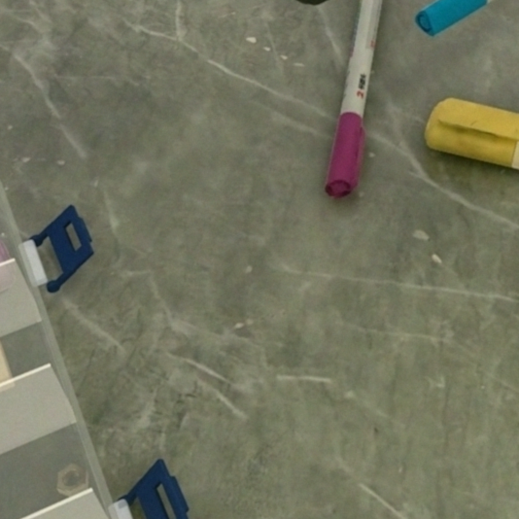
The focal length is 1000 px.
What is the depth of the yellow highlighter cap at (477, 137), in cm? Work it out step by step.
Physical size ≈ 2.3 cm
Edge pixels: (472, 158), (485, 106)
Apparent size = √((485 - 472)² + (158 - 106)²) = 54 px
Distance = focal length × physical size / apparent size = 1000 × 2.3 / 54 = 42.6 cm
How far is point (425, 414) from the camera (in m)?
0.364
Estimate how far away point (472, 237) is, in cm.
41.4
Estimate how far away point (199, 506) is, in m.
0.342
